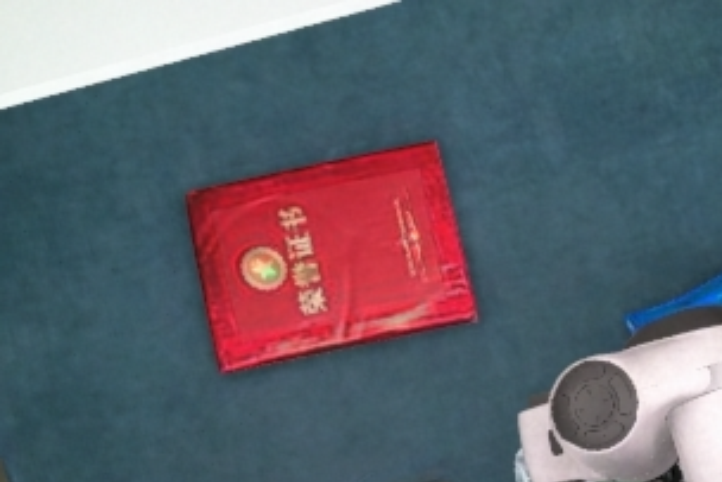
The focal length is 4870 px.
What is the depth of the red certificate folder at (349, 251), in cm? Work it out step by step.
True span ≈ 21.8 cm
Opposite edges: (202, 282), (458, 230)
Span in pixels = √((458 − 202)² + (282 − 230)²) = 261 px
Distance = focal length × true span / span in pixels = 4870 × 21.8 / 261 = 406.8 cm
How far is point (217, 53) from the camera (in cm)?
407.6
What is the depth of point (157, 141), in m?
4.067
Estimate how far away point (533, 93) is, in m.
4.096
